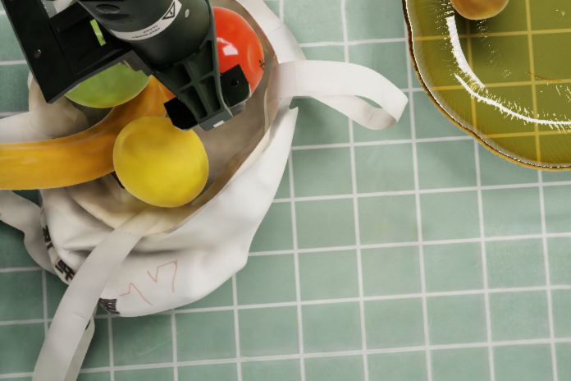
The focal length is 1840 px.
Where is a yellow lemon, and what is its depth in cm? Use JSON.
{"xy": [148, 151], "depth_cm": 128.8}
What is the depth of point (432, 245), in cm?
138.3
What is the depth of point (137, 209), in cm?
133.9
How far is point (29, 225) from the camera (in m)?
1.362
